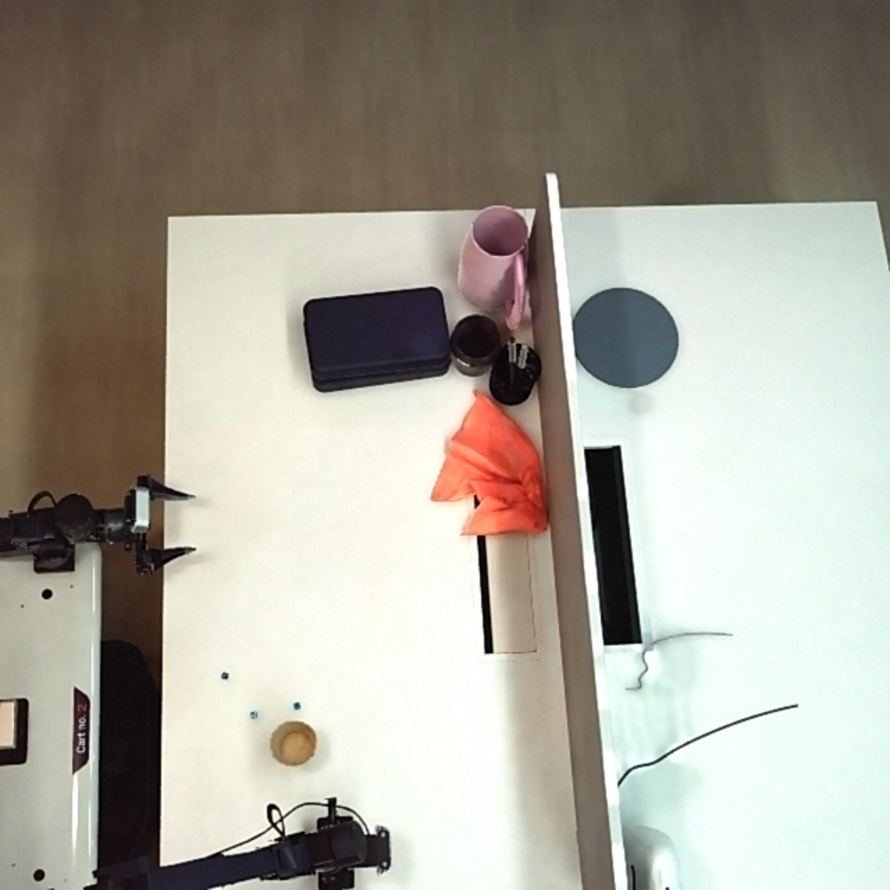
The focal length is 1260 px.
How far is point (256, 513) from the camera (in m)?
2.28
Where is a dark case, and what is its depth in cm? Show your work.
Pixel: (398, 327)
Edge pixels: (306, 340), (447, 324)
Size in pixels = √((447 − 306)² + (340 − 324)²) = 142 px
Physical size ≈ 26.2 cm
Distance from the camera = focal length × physical size ÷ size in pixels = 1260 × 26.2 ÷ 142 = 232.5 cm
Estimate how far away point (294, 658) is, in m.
2.20
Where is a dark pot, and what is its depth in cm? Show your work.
Pixel: (469, 340)
Edge pixels: (475, 314), (475, 376)
Size in pixels = 376 − 314 = 62 px
Physical size ≈ 12.0 cm
Distance from the camera = focal length × physical size ÷ size in pixels = 1260 × 12.0 ÷ 62 = 243.9 cm
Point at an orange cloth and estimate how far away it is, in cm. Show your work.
Pixel: (488, 463)
Edge pixels: (485, 396), (489, 535)
Size in pixels = √((489 − 485)² + (535 − 396)²) = 139 px
Physical size ≈ 26.9 cm
Distance from the camera = focal length × physical size ÷ size in pixels = 1260 × 26.9 ÷ 139 = 243.8 cm
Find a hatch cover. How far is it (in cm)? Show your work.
Pixel: (511, 633)
Edge pixels: (506, 532), (514, 651)
Size in pixels = √((514 − 506)² + (651 − 532)²) = 119 px
Physical size ≈ 21.7 cm
Distance from the camera = focal length × physical size ÷ size in pixels = 1260 × 21.7 ÷ 119 = 229.8 cm
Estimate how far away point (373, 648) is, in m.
2.21
